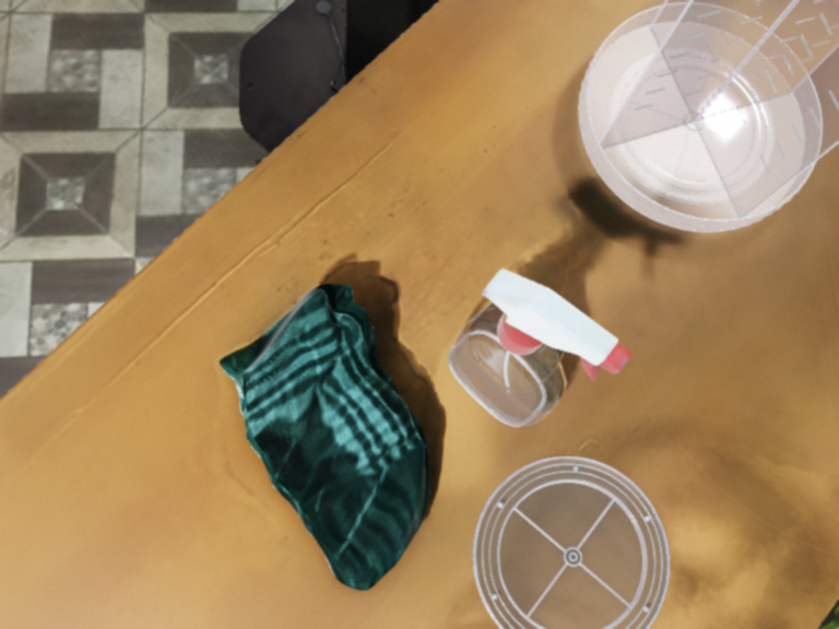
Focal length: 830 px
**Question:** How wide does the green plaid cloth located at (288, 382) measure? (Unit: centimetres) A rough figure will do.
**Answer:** 13 cm

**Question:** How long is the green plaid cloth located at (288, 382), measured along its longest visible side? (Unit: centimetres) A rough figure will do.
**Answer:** 22 cm

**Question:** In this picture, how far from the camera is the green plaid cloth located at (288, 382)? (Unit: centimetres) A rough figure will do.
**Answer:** 66 cm

